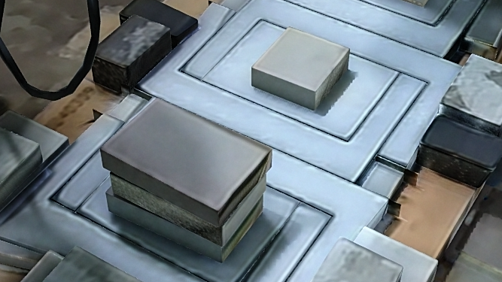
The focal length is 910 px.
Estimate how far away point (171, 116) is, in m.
0.537
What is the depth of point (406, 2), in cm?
69.8
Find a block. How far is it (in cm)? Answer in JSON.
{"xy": [156, 224], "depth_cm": 53.5}
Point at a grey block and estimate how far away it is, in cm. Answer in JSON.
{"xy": [158, 145], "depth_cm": 52.1}
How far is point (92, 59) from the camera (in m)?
0.416
